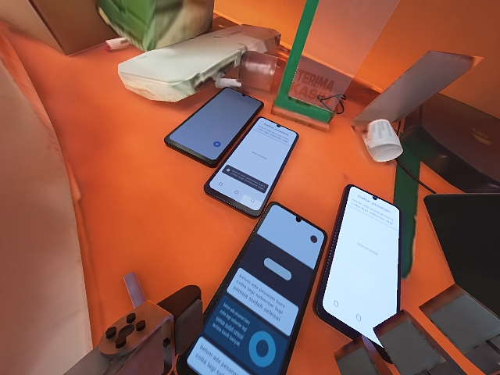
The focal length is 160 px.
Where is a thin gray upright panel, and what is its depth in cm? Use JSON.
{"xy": [423, 86], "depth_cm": 25.6}
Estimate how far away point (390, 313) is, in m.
0.152
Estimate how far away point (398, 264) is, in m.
0.177
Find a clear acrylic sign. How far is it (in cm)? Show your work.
Location: (329, 58)
Opposite edges: (293, 42), (360, 66)
Apparent size = sqrt((360 - 293)^2 + (66 - 42)^2) = 71 px
Actual size: about 9.7 cm
Distance from the camera = focal length * actual size / apparent size = 160 * 9.7 / 71 = 21.9 cm
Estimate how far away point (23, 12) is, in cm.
26.0
